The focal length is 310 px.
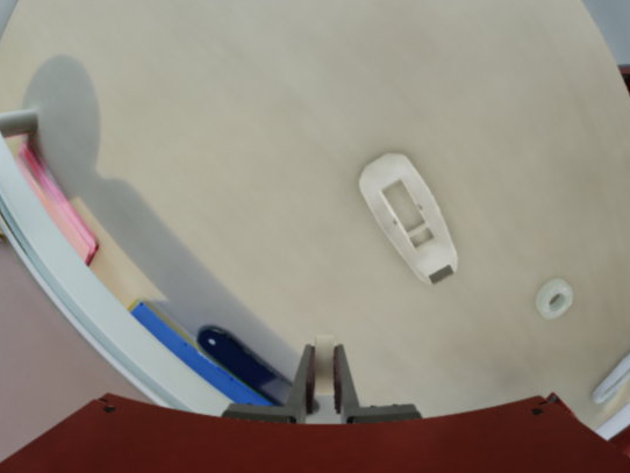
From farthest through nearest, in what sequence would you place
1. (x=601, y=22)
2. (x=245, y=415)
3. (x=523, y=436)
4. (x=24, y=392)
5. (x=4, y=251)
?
(x=601, y=22) → (x=4, y=251) → (x=24, y=392) → (x=245, y=415) → (x=523, y=436)

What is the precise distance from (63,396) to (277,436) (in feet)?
0.792

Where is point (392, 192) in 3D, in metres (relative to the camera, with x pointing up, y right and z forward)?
(0.039, 0.069, 0.267)

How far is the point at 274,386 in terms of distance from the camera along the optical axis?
400 millimetres

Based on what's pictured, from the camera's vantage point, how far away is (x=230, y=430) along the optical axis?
79 millimetres

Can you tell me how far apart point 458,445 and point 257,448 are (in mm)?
56

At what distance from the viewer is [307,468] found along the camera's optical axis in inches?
2.48

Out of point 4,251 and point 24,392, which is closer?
point 24,392

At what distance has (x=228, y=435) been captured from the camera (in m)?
0.076

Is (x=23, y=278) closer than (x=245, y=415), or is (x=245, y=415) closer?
(x=245, y=415)

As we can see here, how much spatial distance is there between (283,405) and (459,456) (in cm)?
41.4

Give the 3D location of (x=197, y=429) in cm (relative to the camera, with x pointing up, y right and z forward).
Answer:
(-5.9, -3.6, 7.7)

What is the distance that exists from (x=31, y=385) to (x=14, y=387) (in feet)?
0.057

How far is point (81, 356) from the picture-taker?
217mm

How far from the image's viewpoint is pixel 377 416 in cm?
9.2

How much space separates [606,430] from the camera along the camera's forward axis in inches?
16.49

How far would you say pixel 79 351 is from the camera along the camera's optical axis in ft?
0.714

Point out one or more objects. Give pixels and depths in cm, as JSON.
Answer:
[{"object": "dark blue elongated slab", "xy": [219, 342], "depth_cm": 37.9}, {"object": "white tape dispenser", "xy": [400, 216], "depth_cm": 27.5}, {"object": "clear tape roll", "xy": [555, 308], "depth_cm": 29.3}]
